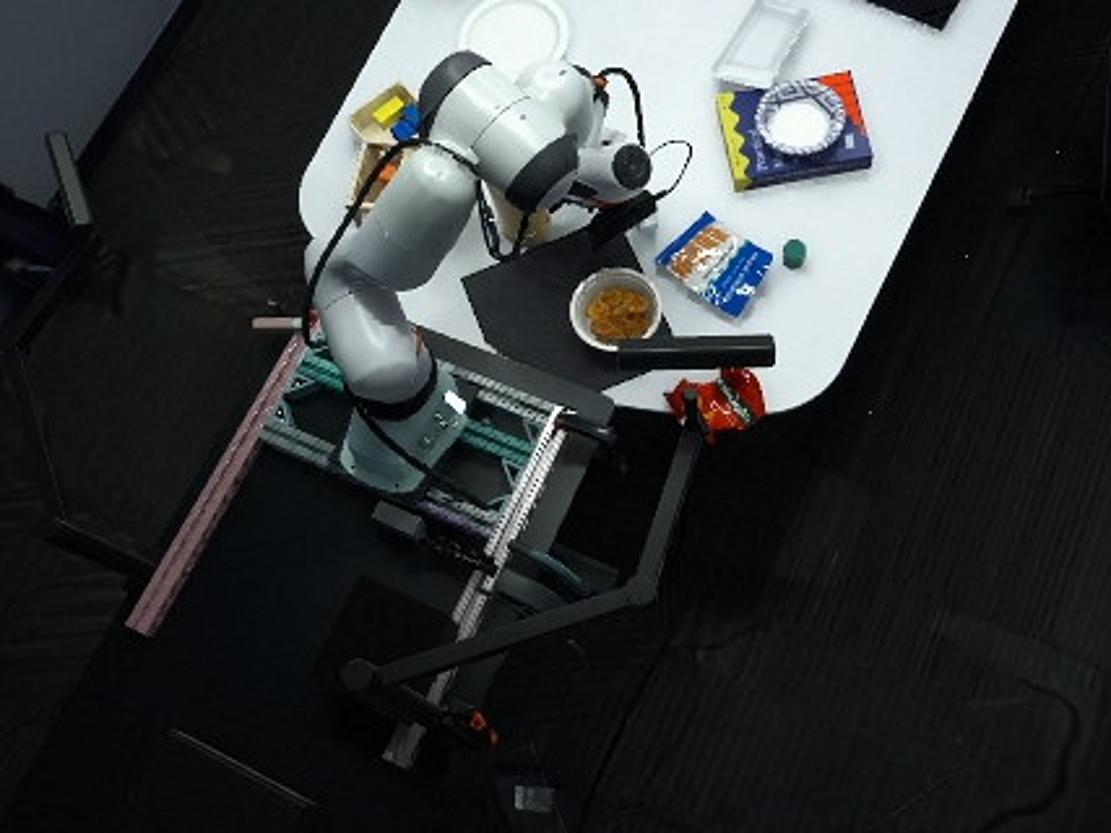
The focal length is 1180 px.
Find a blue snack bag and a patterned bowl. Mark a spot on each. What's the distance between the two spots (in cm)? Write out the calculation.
Blue snack bag: pixel (742, 264), depth: about 201.1 cm
Patterned bowl: pixel (813, 113), depth: about 209.1 cm
Difference in the image plane: about 30.9 cm
Depth difference = 209.1 - 201.1 = 8.0 cm
Straight-line distance = sqrt(difference in the image plane^2 + depth difference^2) = sqrt(30.9^2 + 8.0^2) = 31.9 cm
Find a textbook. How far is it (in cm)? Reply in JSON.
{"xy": [857, 152], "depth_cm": 205.3}
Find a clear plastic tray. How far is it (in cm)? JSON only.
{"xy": [771, 42], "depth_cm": 219.3}
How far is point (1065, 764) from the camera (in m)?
2.333
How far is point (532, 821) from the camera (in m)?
2.417
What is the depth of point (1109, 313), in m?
2.672
